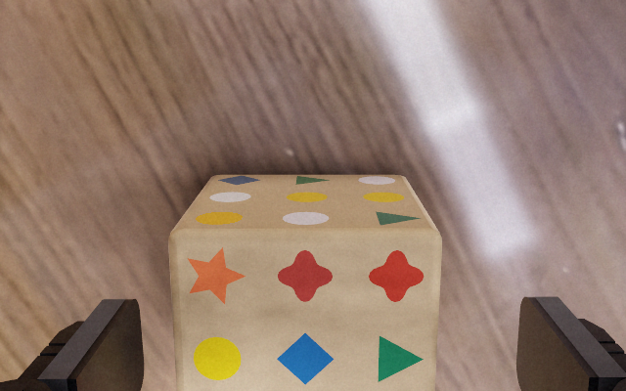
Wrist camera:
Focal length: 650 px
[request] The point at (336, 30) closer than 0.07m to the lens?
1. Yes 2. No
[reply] 2
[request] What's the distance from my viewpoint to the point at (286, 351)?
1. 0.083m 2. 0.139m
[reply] 2
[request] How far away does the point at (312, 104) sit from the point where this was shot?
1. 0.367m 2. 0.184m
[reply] 2
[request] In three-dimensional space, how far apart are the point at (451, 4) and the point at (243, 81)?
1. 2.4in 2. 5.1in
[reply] 1
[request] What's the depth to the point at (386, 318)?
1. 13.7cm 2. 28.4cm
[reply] 1
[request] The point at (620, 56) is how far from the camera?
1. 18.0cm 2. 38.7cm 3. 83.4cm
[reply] 1
